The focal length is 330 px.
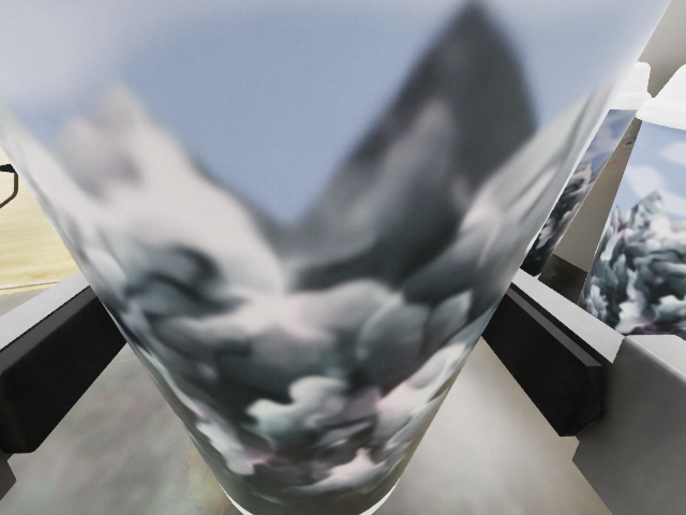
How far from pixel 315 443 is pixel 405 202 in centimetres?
3.9

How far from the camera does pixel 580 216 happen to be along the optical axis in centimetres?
27.7

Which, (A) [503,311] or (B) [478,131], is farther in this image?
(A) [503,311]

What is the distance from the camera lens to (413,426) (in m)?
0.055

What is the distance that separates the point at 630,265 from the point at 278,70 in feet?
0.618

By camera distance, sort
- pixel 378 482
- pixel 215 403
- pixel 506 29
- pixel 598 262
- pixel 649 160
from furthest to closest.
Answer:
pixel 598 262, pixel 649 160, pixel 378 482, pixel 215 403, pixel 506 29

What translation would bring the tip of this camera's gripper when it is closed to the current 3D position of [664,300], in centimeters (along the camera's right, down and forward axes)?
(14.3, 1.6, 6.2)

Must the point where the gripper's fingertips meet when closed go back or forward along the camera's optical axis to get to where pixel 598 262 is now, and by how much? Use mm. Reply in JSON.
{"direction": "forward", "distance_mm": 90}

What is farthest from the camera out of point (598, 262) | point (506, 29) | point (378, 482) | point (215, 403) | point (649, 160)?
point (598, 262)

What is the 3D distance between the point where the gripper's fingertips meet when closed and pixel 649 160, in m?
0.152

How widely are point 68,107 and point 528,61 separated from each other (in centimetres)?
2.8

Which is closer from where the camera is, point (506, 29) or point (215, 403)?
point (506, 29)

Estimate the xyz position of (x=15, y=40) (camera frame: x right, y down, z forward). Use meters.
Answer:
(-0.019, -0.012, 0.018)

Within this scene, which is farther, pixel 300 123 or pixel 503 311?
pixel 503 311

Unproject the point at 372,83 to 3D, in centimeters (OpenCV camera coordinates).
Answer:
(0.2, -1.0, 1.8)

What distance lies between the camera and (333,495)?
62 mm

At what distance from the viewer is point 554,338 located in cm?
4.7

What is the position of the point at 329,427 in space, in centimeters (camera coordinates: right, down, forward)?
(-0.2, 2.3, 4.4)

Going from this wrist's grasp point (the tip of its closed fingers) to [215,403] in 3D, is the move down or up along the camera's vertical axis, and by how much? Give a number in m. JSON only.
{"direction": "down", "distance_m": 0.017}

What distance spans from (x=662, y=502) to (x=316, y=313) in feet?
0.137

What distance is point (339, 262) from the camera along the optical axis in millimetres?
26

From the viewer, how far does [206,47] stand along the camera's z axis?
17 millimetres

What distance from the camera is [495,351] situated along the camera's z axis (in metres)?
0.062

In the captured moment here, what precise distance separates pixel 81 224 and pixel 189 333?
0.013 metres

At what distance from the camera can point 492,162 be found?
0.079 ft

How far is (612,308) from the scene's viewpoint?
16.4 centimetres
